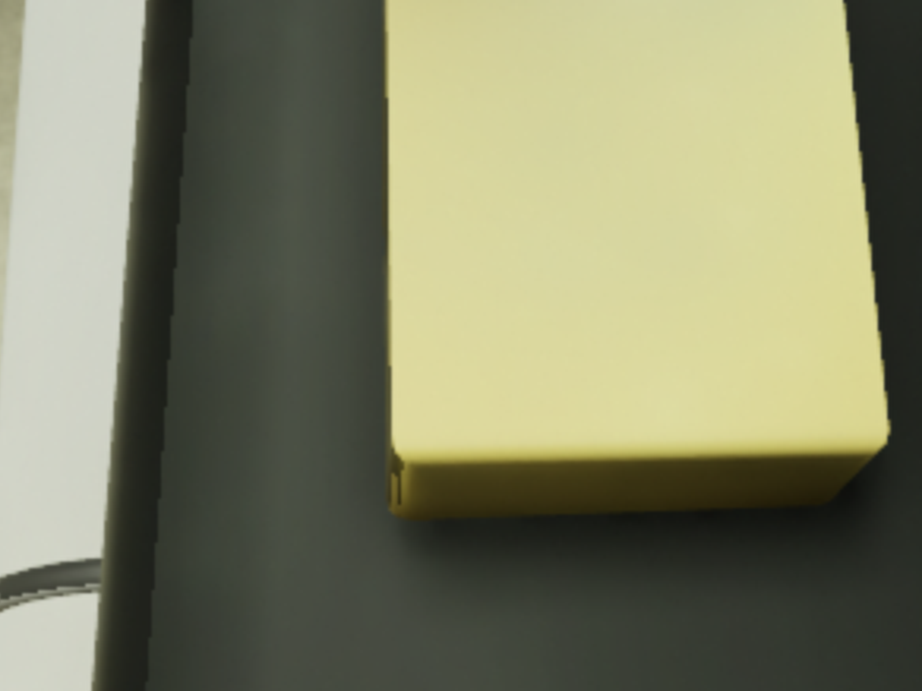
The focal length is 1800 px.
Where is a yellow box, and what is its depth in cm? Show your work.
Position in the image: (680, 184)
Edges: (382, 224), (865, 218)
Size in the image = √((865 − 382)² + (224 − 218)²) = 483 px
True size ≈ 6.6 cm
Depth = focal length × true size / size in the image = 1800 × 6.6 / 483 = 24.6 cm
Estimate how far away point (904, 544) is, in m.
0.261
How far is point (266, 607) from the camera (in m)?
0.255
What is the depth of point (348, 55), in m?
0.284
